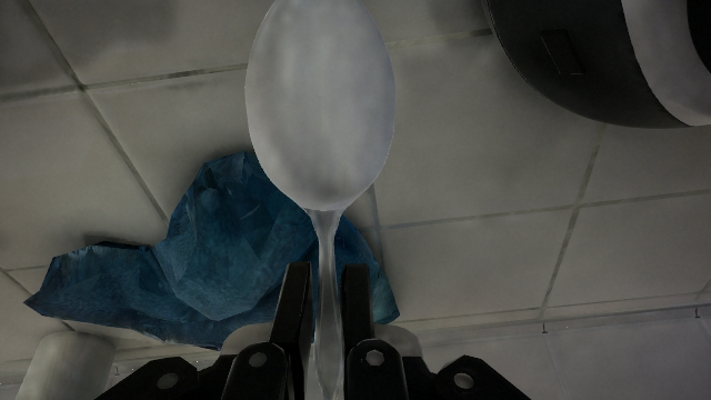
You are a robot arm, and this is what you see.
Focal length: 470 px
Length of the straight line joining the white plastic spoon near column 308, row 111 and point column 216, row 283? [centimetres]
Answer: 15.2 cm
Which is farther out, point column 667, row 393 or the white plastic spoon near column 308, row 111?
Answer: Point column 667, row 393
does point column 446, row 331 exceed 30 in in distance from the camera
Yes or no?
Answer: No
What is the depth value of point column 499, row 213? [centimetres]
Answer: 26.4 cm
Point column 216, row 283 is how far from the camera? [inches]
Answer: 8.8 in
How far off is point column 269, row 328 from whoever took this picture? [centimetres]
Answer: 12.1 cm
